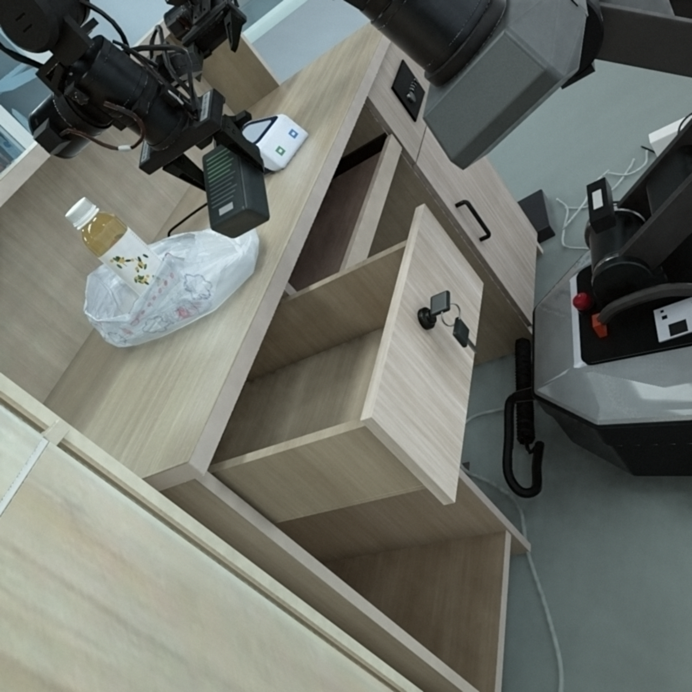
Operator: Is point (105, 62) nearer the camera than the drink bottle at pixel (133, 258), or is it the reverse?
Robot: point (105, 62)
Operator: How far away does point (605, 144) sit from the point where this was shot (m)?
Robot: 1.996
Operator: Depth of point (398, 238) from the viewer (m)?
Robot: 1.469
Operator: Which has more distance from the camera: point (511, 655) or point (300, 485)?
Robot: point (511, 655)
